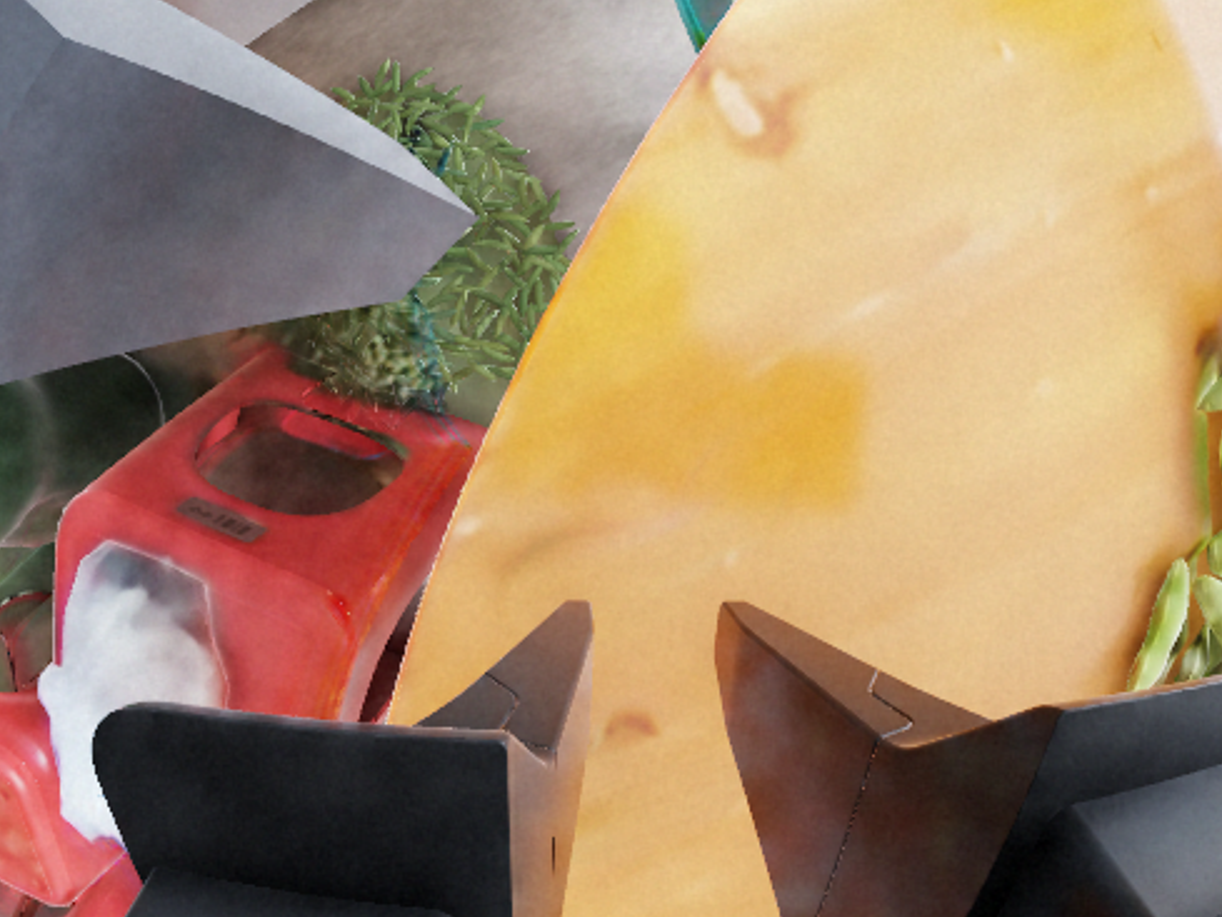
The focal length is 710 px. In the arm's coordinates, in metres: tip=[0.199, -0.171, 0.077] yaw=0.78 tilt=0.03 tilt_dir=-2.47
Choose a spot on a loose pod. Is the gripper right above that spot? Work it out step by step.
Loose pod: pixel (1163, 643)
Spot straight below the gripper: (637, 535)
Gap right in the image ≈ 0.156 m
Gap up in the image ≈ -0.028 m
Image right, in the arm's axes = (cos(yaw), sin(yaw)) = (cos(0.78), sin(0.78)) = (0.711, 0.703)
Image up, in the arm's axes = (-sin(yaw), cos(yaw)) = (-0.703, 0.711)
Move = gap right × image right + gap up × image up = 0.156 × (0.711, 0.703) + (-0.028) × (-0.703, 0.711) = (0.131, 0.090) m
Target = tip + move = (0.199, -0.171) + (0.131, 0.090) = (0.330, -0.081) m
Distance to move = √(0.131² + 0.090²) = 0.159 m
Lined up (within 0.02 m)? 0.159 ≥ 0.02, so no
